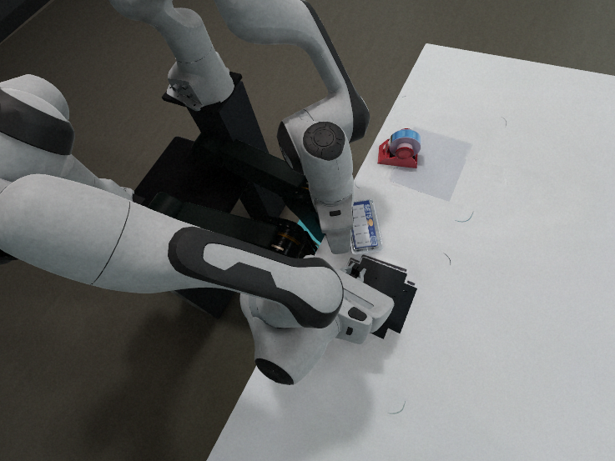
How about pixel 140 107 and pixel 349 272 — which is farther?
pixel 140 107

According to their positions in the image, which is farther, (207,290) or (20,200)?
(207,290)

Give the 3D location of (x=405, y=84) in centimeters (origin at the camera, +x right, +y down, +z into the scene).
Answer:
(28.1, -41.7, 101.9)

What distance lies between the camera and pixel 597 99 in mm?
899

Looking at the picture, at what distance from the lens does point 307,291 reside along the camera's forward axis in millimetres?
473

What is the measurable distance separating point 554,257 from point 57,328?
1933 mm

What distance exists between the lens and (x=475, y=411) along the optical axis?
63.0 cm

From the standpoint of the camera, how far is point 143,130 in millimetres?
2170

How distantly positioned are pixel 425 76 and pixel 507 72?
0.715 ft

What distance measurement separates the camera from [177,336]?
153.8 centimetres

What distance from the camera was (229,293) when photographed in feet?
5.069

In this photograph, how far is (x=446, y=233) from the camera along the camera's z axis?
0.792 meters

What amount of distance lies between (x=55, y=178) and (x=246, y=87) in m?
2.018

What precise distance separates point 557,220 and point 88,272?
0.869 meters

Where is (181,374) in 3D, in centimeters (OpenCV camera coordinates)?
(-51.8, 59.4, 146.0)

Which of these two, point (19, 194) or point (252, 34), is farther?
point (252, 34)

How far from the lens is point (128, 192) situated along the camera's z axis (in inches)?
37.87
